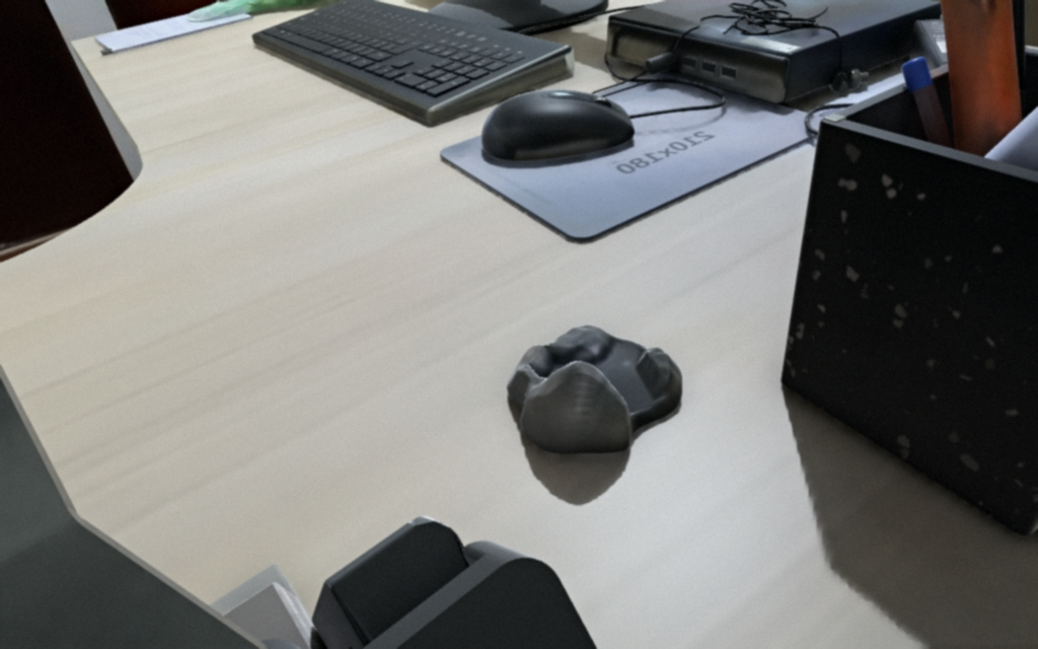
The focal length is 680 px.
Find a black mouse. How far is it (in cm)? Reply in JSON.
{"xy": [557, 114], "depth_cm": 44.2}
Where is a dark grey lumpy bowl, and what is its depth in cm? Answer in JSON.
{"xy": [601, 388], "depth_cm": 23.1}
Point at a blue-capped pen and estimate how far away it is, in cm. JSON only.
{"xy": [930, 100], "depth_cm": 20.8}
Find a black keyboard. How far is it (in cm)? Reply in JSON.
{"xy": [398, 40], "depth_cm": 69.9}
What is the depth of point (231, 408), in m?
0.291
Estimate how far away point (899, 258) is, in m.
0.196
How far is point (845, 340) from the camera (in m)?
0.225
